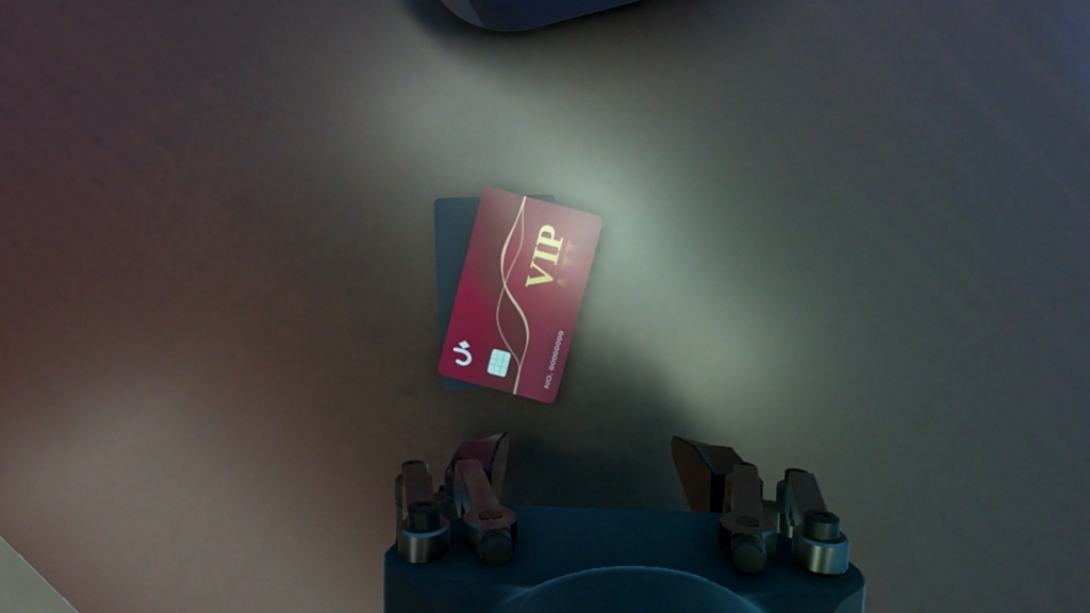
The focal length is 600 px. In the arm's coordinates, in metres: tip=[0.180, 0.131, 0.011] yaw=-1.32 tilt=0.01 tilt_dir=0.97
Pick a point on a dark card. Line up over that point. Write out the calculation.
Dark card: at (453, 251)
Where the gripper would land: (585, 415)
Offset right in the picture ≈ -0.060 m
Offset up in the picture ≈ 0.073 m
Picture right, in the arm's axes = (cos(yaw), sin(yaw)) = (cos(-1.32), sin(-1.32)) = (0.248, -0.969)
Picture up, in the arm's axes = (-sin(yaw), cos(yaw)) = (0.969, 0.248)
Move = offset right * picture right + offset up * picture up = -0.060 * (0.248, -0.969) + 0.073 * (0.969, 0.248) = (0.056, 0.076) m
Goal = tip + move = (0.180, 0.131) + (0.056, 0.076) = (0.236, 0.207) m
Distance to move = sqrt(0.056^2 + 0.076^2) = 0.094 m
Lined up to begin with (within 0.02 m)? 0.094 >= 0.02, so no
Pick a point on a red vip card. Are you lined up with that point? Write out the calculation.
Red vip card: at (533, 260)
Where the gripper would land: (585, 415)
Offset right in the picture ≈ -0.023 m
Offset up in the picture ≈ 0.070 m
Picture right, in the arm's axes = (cos(yaw), sin(yaw)) = (cos(-1.32), sin(-1.32)) = (0.248, -0.969)
Picture up, in the arm's axes = (-sin(yaw), cos(yaw)) = (0.969, 0.248)
Move = offset right * picture right + offset up * picture up = -0.023 * (0.248, -0.969) + 0.070 * (0.969, 0.248) = (0.062, 0.040) m
Goal = tip + move = (0.180, 0.131) + (0.062, 0.040) = (0.242, 0.171) m
Distance to move = sqrt(0.062^2 + 0.040^2) = 0.074 m
Lined up (within 0.02 m)? 0.074 >= 0.02, so no
